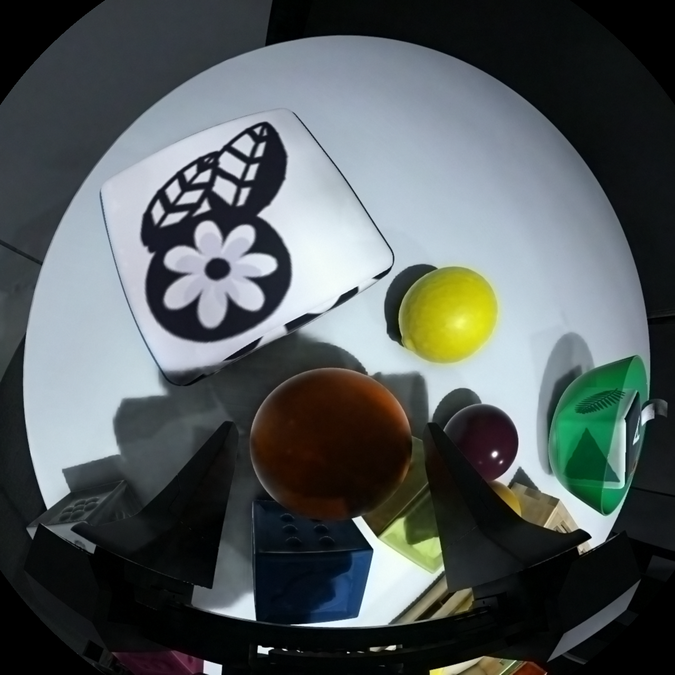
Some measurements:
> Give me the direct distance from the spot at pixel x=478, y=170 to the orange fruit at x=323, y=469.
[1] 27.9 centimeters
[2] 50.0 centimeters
[1] 27.9 centimeters
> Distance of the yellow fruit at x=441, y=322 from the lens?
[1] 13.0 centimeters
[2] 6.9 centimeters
[1] 13.0 centimeters
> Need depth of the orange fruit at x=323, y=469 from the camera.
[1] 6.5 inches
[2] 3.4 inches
[2] 3.4 inches
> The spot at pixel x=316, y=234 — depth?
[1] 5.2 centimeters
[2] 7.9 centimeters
[2] 7.9 centimeters
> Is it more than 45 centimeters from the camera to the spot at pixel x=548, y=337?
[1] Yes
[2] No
[2] No
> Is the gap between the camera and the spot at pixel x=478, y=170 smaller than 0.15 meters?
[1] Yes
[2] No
[2] No
